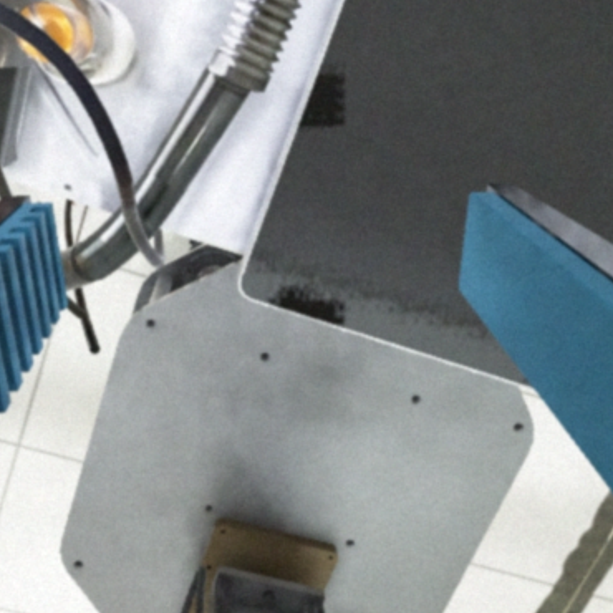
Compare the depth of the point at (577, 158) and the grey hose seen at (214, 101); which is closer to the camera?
the grey hose seen at (214, 101)
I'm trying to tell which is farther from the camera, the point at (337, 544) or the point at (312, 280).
the point at (337, 544)
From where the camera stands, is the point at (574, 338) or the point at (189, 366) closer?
the point at (574, 338)
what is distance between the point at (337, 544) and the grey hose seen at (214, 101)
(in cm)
75.1 centimetres
